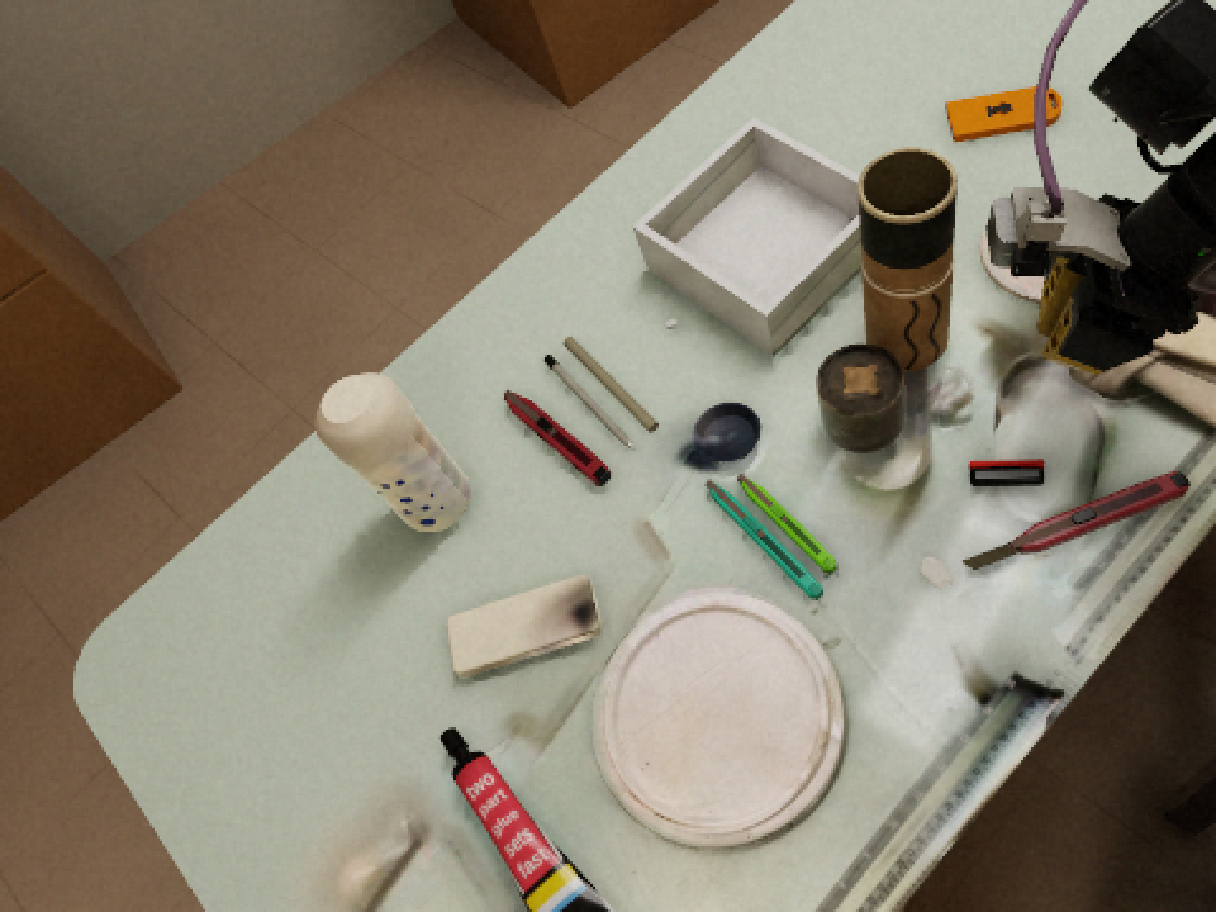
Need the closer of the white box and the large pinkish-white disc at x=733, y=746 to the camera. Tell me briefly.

The closer one is the large pinkish-white disc.

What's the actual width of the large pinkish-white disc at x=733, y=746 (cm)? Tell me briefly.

Around 18.3 cm, I'd say.

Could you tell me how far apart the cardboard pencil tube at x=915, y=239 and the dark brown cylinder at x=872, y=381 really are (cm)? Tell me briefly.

About 12.0 cm.

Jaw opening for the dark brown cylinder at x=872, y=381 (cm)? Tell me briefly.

6.3 cm or so.

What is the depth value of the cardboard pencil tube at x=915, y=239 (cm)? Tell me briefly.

I'd estimate 69.8 cm.

